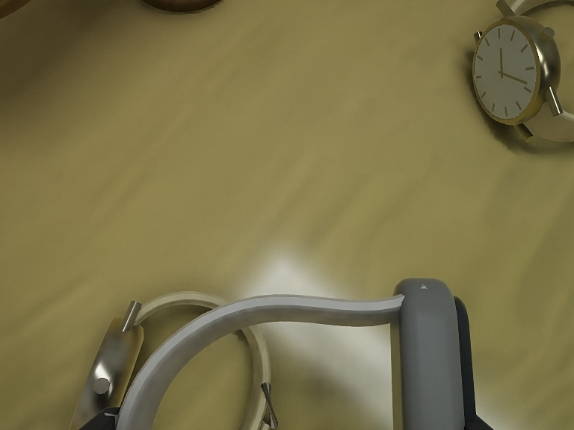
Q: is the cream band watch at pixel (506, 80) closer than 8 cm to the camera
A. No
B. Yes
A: A.
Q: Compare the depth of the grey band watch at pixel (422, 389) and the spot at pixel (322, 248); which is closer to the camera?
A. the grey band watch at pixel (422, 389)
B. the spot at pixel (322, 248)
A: A.
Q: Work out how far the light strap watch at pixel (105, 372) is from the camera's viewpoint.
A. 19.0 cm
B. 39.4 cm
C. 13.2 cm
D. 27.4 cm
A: C.
